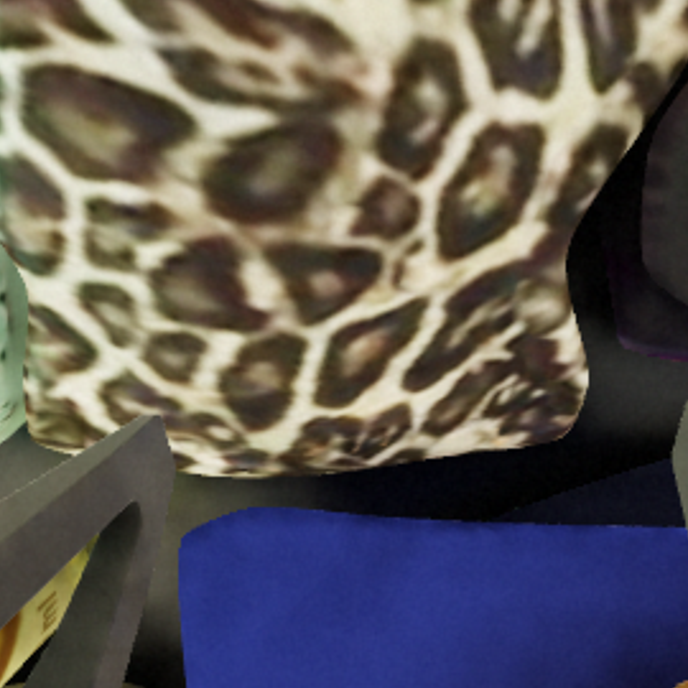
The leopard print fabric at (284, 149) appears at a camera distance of 13.8cm.
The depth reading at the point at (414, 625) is 16.1cm.
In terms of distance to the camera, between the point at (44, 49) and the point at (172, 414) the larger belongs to the point at (172, 414).
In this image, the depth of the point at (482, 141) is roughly 13.5cm.
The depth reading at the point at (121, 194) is 15.3cm.
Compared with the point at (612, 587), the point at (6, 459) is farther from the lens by 8.4cm.
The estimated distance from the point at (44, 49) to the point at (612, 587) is 17.4cm.
